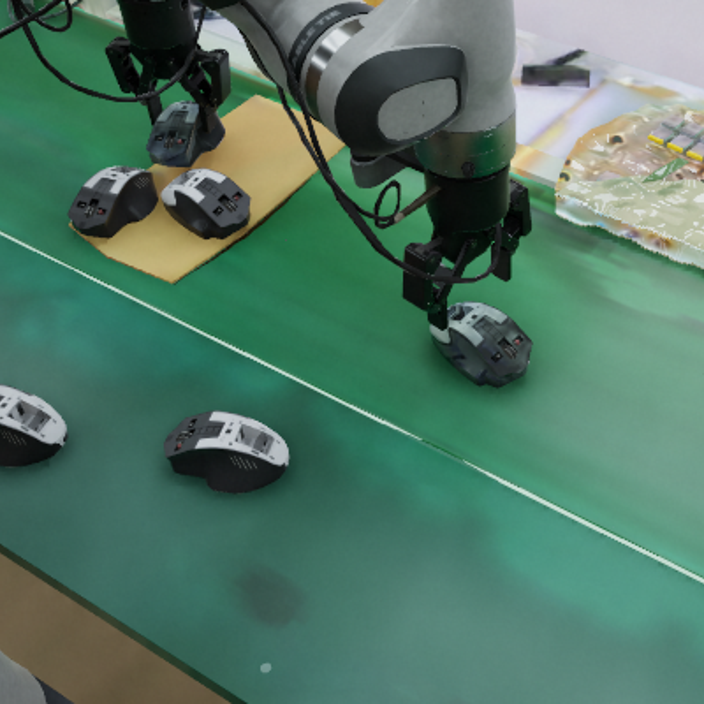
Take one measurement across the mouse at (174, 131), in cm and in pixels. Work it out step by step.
True span ≈ 7.0 cm
Edge pixels: (155, 122), (210, 150)
Apparent span = √((210 - 155)² + (150 - 122)²) = 62 px
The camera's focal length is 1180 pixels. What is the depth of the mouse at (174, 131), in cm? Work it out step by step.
Depth = focal length × true span / apparent span = 1180 × 7.0 / 62 = 133.2 cm
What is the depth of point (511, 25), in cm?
91.9
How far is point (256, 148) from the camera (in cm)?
145.2
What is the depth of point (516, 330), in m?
1.177
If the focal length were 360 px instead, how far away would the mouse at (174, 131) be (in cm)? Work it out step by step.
Depth = focal length × true span / apparent span = 360 × 7.0 / 62 = 40.6 cm
